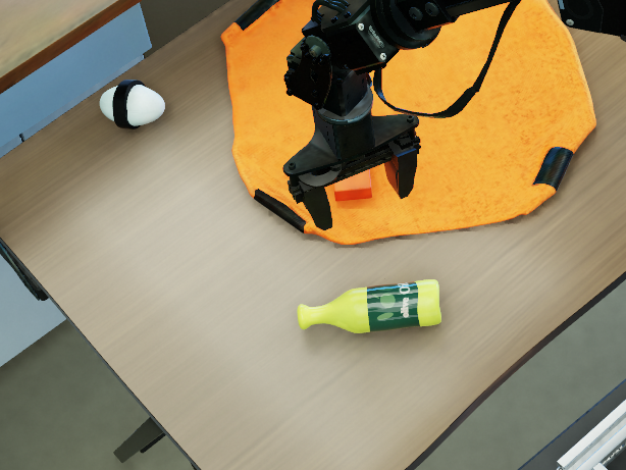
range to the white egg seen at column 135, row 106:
107.0 cm
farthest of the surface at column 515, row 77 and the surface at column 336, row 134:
the surface at column 515, row 77
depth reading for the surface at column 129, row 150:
108.8 cm
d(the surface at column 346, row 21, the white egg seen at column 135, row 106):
35.8 cm
